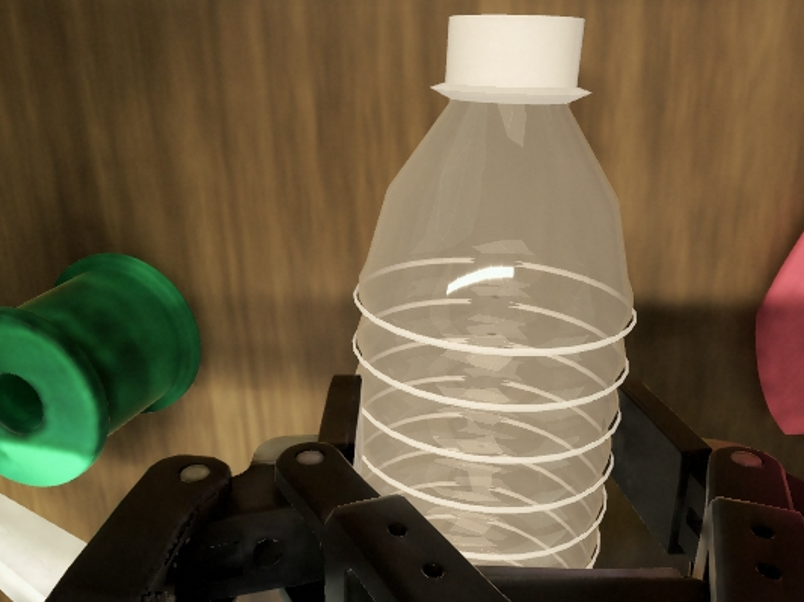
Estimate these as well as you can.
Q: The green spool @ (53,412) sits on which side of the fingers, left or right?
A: Left
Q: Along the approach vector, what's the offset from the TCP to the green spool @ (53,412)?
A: 1.4 centimeters
